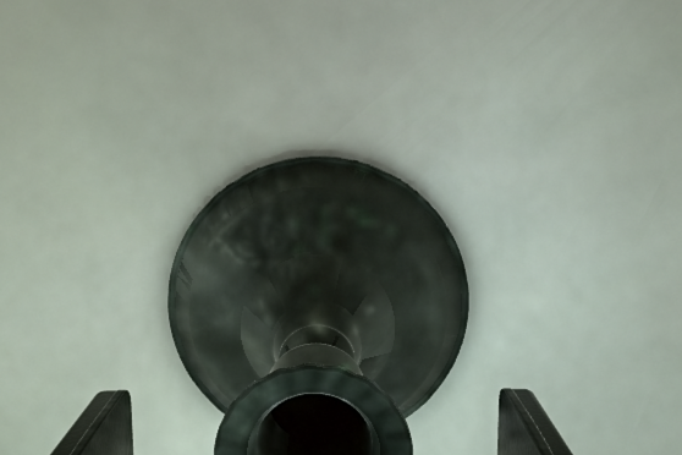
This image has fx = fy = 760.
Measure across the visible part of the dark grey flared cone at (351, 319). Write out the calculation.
True span ≈ 9.4 cm
Edge pixels: (168, 319), (468, 319)
Span in pixels = 468 - 168 = 300 px
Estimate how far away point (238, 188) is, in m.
0.23
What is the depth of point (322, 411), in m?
0.18
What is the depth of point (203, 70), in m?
0.23
